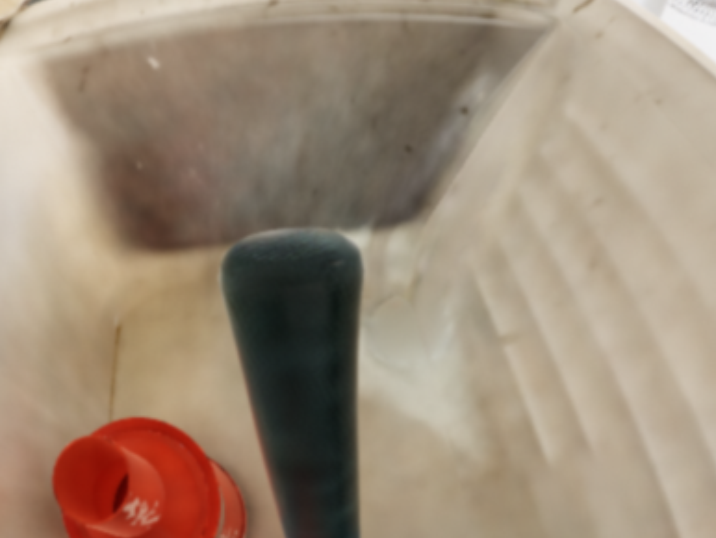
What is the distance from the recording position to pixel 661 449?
184 millimetres

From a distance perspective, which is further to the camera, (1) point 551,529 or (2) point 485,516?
(2) point 485,516

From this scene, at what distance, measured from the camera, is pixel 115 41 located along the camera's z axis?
24.0 cm

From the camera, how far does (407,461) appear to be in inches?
12.45

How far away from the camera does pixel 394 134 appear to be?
33.6cm

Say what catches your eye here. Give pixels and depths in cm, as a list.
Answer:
- red container (151, 511): 19.0 cm
- teal scrub brush (297, 290): 7.5 cm

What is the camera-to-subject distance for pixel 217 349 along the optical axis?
0.366 metres

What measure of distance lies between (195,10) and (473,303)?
0.291 meters

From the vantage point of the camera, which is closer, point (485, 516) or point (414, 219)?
point (485, 516)

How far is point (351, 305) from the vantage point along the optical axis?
82mm

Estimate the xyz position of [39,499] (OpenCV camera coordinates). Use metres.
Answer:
(-0.202, 0.148, 0.213)

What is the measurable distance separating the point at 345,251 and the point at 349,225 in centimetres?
31.7

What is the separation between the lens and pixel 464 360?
13.48 inches

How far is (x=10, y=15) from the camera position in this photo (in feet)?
0.714

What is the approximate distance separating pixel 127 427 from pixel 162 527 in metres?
0.071

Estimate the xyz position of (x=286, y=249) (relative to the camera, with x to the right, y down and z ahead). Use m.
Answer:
(-0.013, -0.003, 0.079)

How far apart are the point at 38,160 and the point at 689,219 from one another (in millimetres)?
414

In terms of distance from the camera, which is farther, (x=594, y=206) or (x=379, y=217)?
(x=379, y=217)
